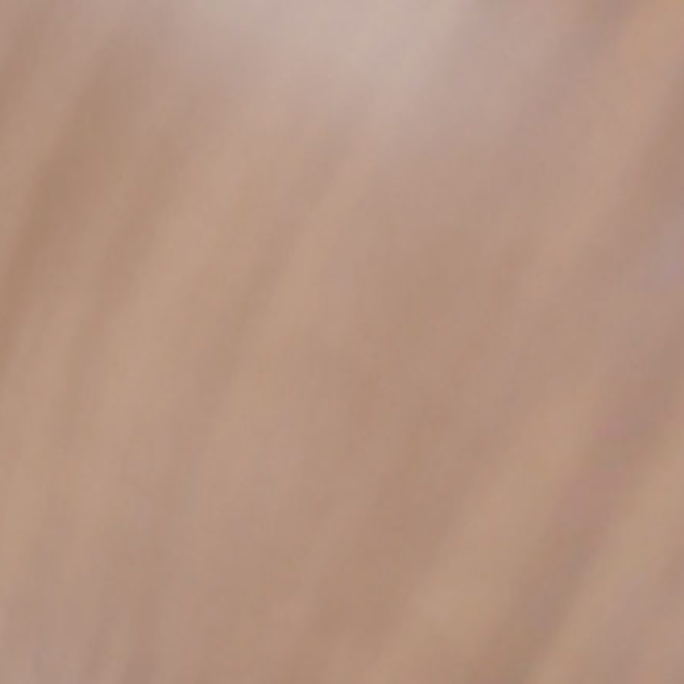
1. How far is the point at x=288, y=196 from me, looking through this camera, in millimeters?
100 millimeters.
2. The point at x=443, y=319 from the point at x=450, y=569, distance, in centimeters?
3.4 centimeters.
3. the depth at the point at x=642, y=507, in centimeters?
9.2 centimeters.
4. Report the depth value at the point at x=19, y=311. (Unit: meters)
0.110 meters.
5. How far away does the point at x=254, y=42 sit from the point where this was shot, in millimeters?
100 millimeters.
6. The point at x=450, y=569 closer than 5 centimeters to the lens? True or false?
False.
